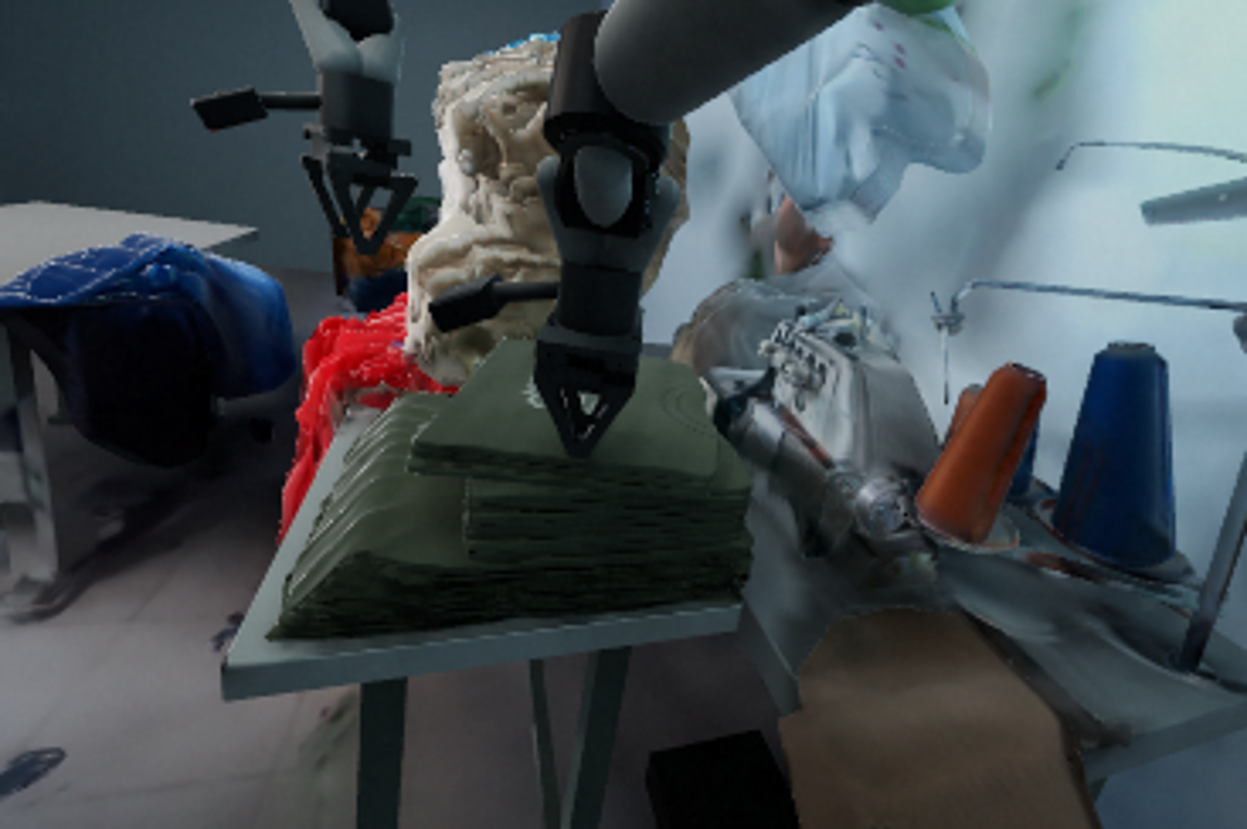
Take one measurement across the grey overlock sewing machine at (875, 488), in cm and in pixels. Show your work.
True size ≈ 33.0 cm
Opposite edges: (771, 339), (937, 576)
Size in pixels = sqrt((937 - 771)^2 + (576 - 339)^2) = 289 px
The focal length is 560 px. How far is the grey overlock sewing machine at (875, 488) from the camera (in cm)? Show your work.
Depth = focal length * true size / size in pixels = 560 * 33.0 / 289 = 63.9 cm
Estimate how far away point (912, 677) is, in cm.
49.3
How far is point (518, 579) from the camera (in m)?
0.44
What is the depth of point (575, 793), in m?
0.65
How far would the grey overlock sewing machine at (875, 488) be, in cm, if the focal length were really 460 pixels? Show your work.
Depth = focal length * true size / size in pixels = 460 * 33.0 / 289 = 52.5 cm
